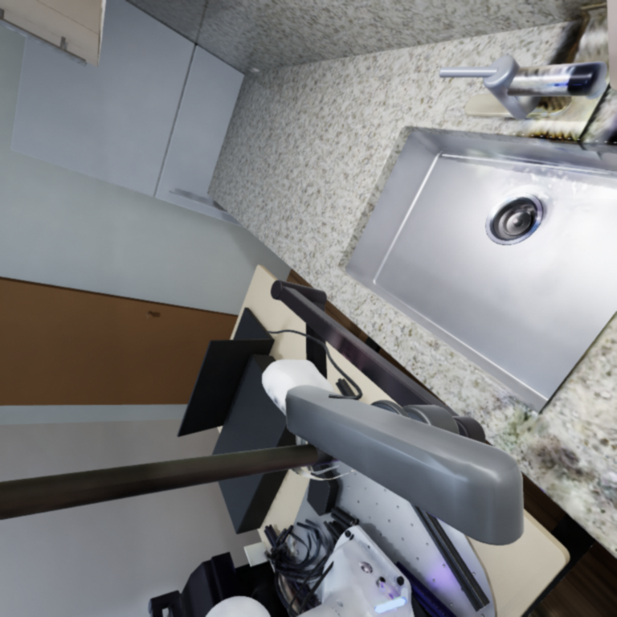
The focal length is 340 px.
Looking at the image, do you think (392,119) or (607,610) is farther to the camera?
(607,610)

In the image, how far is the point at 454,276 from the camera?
82.4cm

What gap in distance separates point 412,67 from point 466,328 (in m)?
0.633

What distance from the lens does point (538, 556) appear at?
1.673 feet

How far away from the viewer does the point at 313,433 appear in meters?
0.240

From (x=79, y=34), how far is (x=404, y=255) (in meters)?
0.882

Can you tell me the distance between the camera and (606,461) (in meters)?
0.430

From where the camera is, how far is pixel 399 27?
2.525ft

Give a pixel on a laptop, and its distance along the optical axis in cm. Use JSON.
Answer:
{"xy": [216, 390], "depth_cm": 111.3}

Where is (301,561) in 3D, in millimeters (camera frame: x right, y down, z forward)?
(-18, 669, 900)

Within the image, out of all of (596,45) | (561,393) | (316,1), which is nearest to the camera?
(561,393)

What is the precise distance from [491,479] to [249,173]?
1.547m

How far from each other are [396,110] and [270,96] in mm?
839

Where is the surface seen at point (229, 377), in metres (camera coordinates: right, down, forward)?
(-0.262, 0.230, 1.127)

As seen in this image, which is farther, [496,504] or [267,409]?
[267,409]

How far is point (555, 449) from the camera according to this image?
0.474 metres

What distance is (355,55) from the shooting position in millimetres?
998

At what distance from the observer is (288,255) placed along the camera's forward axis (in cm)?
112.7
